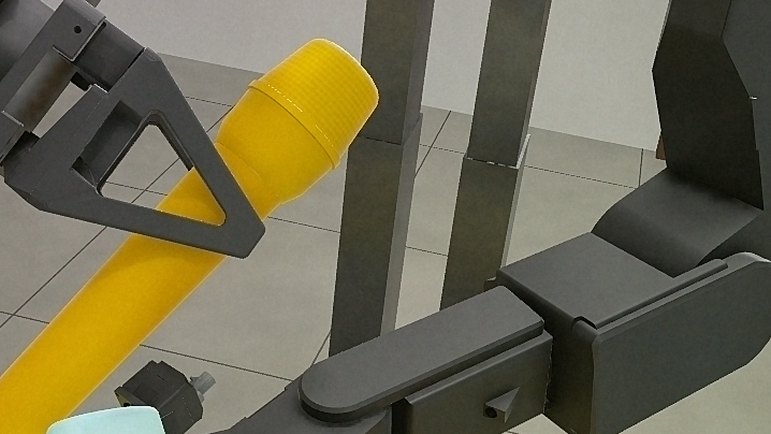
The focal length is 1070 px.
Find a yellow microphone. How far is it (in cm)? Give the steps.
Position in the image: (83, 345)
Opposite edges: (25, 350), (79, 404)
Apparent size = √((79 − 25)² + (404 − 350)²) = 76 px
Real size ≈ 2.8 cm
Depth = focal length × real size ÷ apparent size = 1070 × 2.8 ÷ 76 = 39.4 cm
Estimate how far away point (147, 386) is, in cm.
45.7
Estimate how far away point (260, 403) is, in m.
1.979
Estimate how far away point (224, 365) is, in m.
2.065
